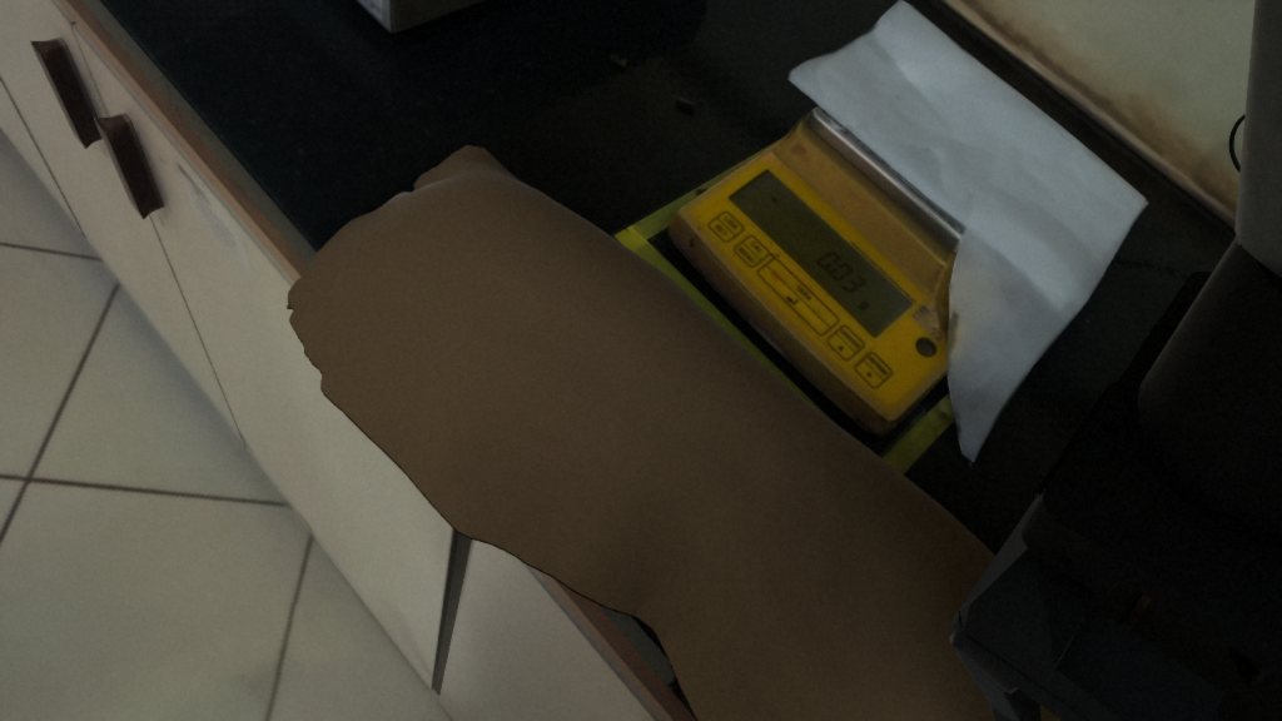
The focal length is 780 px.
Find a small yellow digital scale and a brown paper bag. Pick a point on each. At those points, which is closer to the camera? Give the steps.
Small yellow digital scale: at (780, 247), depth ≈ 43.3 cm
Brown paper bag: at (537, 457), depth ≈ 33.1 cm
Compare the depths: 33.1 < 43.3
Closer: brown paper bag
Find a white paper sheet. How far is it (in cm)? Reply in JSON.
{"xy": [1062, 195], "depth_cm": 44.5}
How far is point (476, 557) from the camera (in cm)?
52.1
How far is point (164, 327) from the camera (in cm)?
113.7
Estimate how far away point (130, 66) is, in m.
0.521
